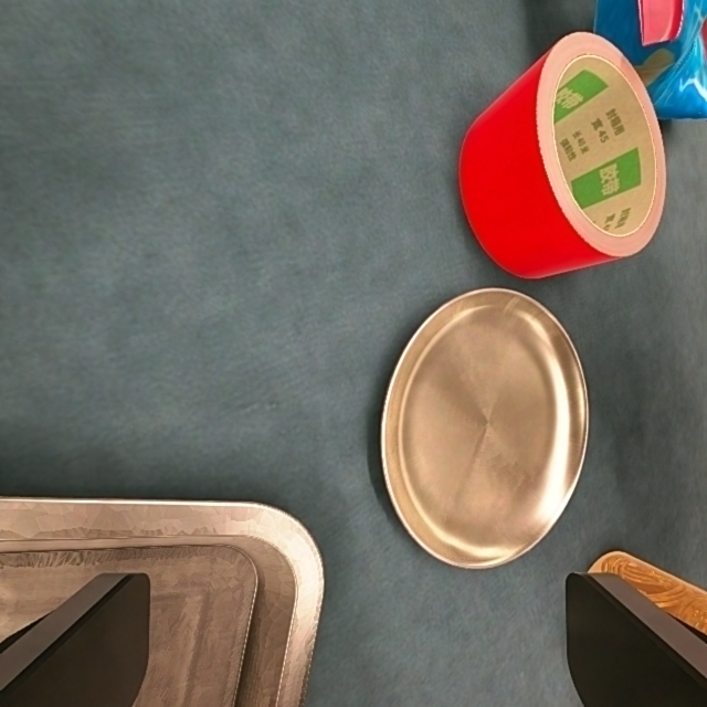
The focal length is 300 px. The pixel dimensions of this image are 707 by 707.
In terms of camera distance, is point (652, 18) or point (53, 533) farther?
point (652, 18)

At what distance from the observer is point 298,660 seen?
0.356 ft

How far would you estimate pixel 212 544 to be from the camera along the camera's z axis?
11.2cm

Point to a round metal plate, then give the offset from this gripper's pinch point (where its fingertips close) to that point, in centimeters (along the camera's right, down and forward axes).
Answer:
(465, 485), offset (5.8, 1.9, 10.0)

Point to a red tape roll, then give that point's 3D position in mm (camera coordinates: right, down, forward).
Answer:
(563, 138), at (125, -128, 181)

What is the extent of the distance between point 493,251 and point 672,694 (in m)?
0.17

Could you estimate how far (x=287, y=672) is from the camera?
0.351 feet

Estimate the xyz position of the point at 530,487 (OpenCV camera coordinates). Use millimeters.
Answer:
(103, 78, 177)

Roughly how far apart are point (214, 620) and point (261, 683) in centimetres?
2.7

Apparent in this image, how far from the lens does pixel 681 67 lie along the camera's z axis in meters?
0.19

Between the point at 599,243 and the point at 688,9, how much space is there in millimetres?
112

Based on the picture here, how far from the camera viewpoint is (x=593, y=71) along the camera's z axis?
0.476ft

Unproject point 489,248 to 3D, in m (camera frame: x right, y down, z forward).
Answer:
(0.074, -0.057, 0.165)

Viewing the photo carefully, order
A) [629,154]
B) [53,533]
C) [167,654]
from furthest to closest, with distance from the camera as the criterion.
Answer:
[629,154]
[167,654]
[53,533]

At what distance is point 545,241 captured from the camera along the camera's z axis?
0.14 meters

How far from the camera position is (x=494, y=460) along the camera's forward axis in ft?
0.55

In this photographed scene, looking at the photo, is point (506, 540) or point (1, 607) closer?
point (1, 607)

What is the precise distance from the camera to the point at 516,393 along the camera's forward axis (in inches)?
6.86

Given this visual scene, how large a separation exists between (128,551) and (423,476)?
0.12m
